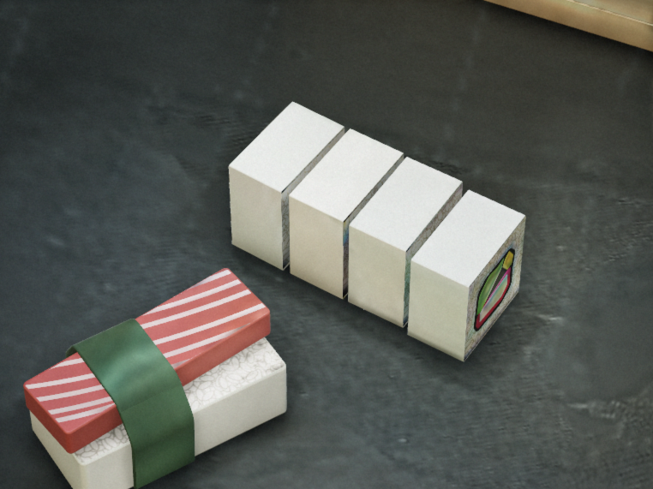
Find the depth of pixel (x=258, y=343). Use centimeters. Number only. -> 68.9
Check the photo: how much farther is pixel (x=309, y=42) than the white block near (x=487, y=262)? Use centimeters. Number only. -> 12.0
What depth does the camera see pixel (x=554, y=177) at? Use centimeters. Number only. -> 76.8
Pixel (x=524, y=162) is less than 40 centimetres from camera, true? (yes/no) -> No
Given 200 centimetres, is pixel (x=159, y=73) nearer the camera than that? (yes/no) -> Yes
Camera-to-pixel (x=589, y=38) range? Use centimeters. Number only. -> 81.4
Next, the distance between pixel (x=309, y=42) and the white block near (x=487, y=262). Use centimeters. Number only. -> 15.3
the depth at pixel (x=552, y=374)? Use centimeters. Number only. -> 71.1
